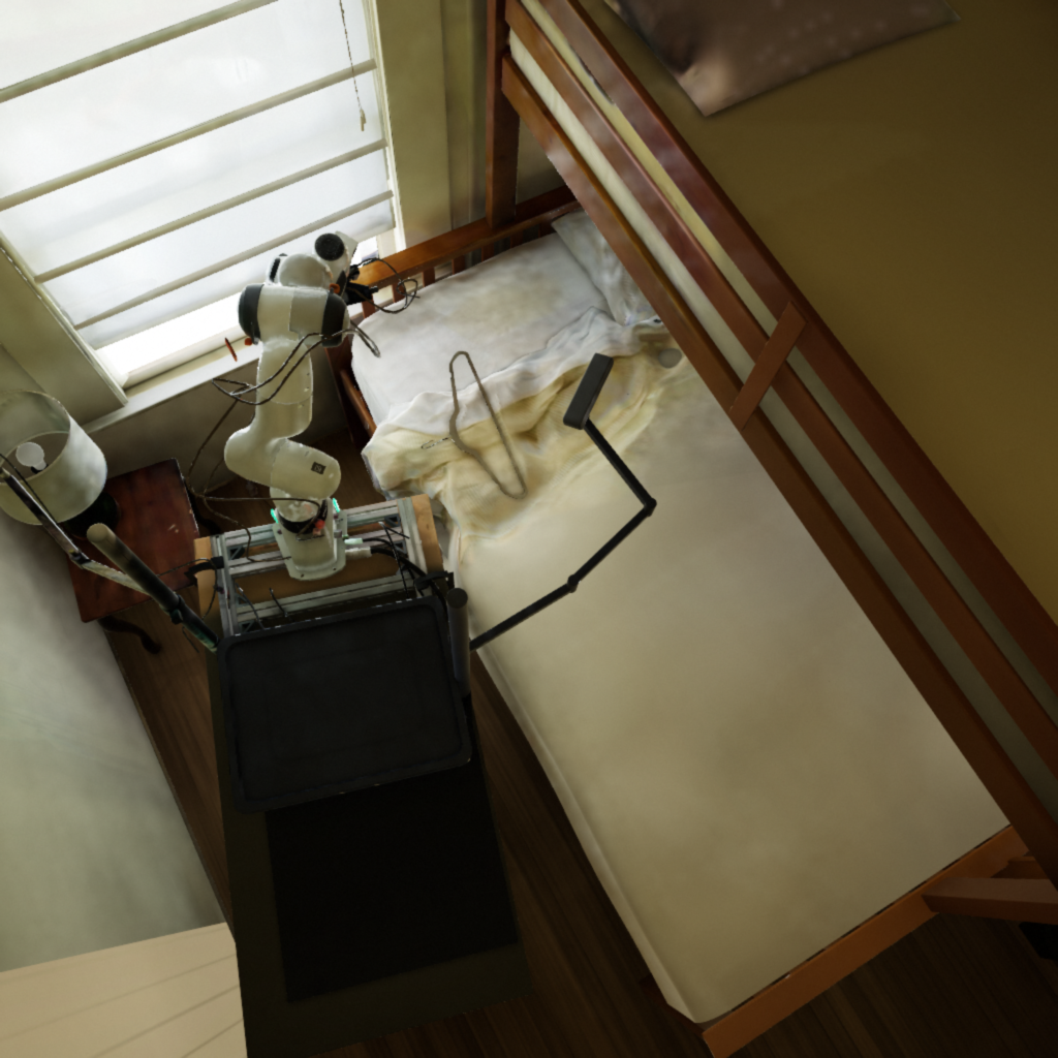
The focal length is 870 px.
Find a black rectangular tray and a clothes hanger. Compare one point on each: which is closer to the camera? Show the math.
Black rectangular tray: pixel (405, 697), depth ≈ 192.8 cm
Clothes hanger: pixel (453, 431), depth ≈ 231.2 cm
Comparison: 192.8 < 231.2
Answer: black rectangular tray
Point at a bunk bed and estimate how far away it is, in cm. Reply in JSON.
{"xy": [982, 745], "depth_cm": 148.0}
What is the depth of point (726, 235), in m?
1.491
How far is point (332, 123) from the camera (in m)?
2.035
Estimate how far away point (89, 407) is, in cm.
241.0
